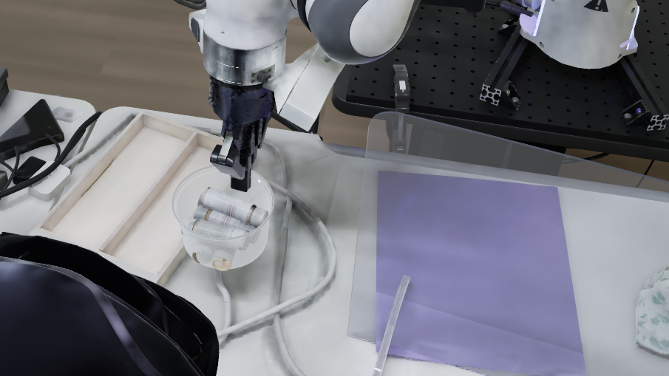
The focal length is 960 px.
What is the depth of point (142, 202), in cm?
125.6
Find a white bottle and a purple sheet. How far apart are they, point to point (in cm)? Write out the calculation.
White bottle: at (214, 196), depth ≈ 111.5 cm
Purple sheet: at (396, 351), depth ≈ 115.0 cm
Difference across the image ≈ 28.4 cm
Depth difference = 115.0 − 111.5 = 3.5 cm
Straight-line distance = √(difference across the image² + depth difference²) = √(28.4² + 3.5²) = 28.6 cm
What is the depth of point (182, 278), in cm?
120.6
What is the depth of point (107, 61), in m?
2.594
